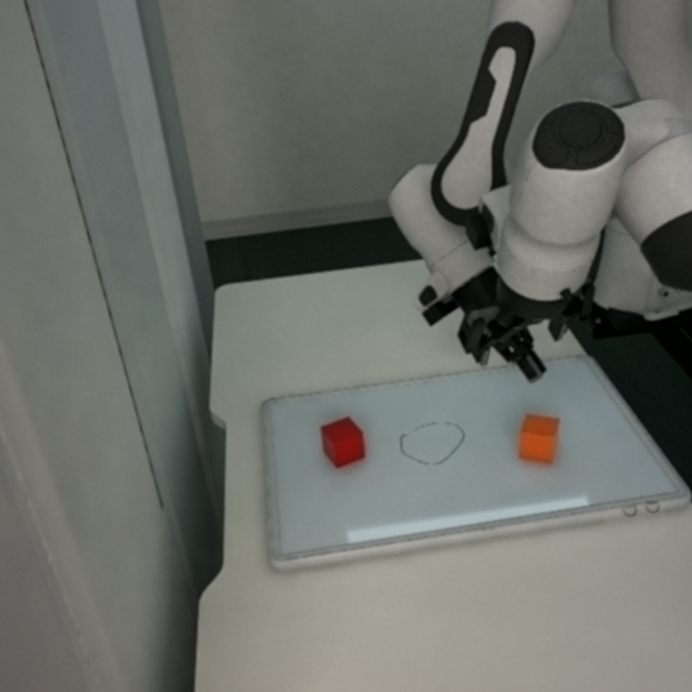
[request] Is the separation between the orange cube at pixel <545, 437> and the camera under 50 centimetres? Return a boolean.
[reply] false
[request] Range to the whiteboard at pixel <430, 484>?
[reply] approx. 119.1 centimetres
[request] is pixel <494, 47> further away than 200 centimetres from cam
Return a boolean.
[reply] false
[request] Need to know if pixel <571, 371> is further from the camera than pixel <569, 494>. Return a boolean.
[reply] true
